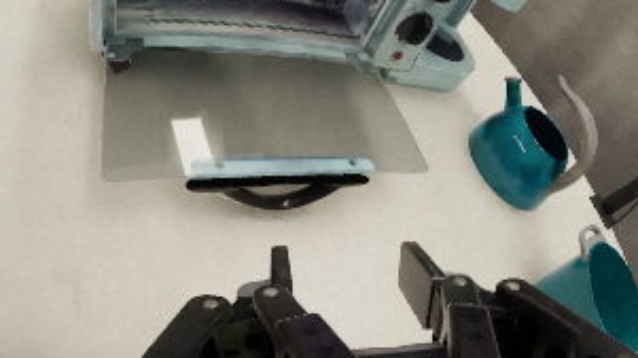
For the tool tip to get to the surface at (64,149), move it 188 mm to the left, 34 mm up and 130 mm forward.
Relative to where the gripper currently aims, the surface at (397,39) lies 93 mm to the right and 124 mm up.
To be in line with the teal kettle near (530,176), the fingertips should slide 241 mm to the right.
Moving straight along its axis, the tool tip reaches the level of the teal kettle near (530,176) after 199 mm.
